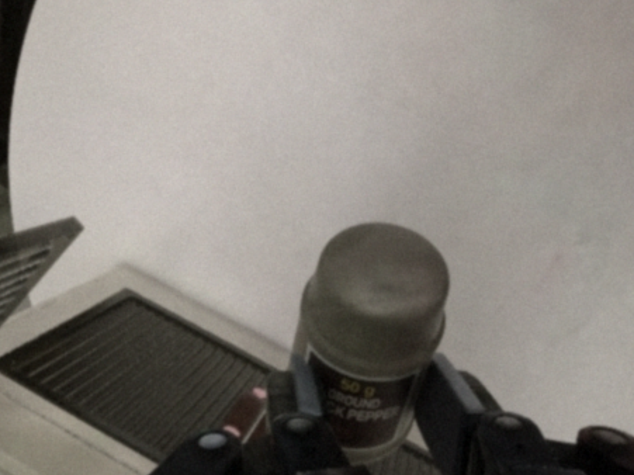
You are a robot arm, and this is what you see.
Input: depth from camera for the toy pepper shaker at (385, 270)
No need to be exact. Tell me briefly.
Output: From the viewpoint of this photo, the toy pepper shaker at (385, 270) is 5 inches away.
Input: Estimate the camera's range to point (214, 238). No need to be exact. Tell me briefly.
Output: The camera is separated from point (214, 238) by 25 inches.
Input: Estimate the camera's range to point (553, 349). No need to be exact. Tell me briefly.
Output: Relative to the camera, point (553, 349) sits at a depth of 23 inches.
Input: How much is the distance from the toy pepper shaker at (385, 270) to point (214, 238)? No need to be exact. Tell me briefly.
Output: As the crow flies, the toy pepper shaker at (385, 270) to point (214, 238) is 20 inches.
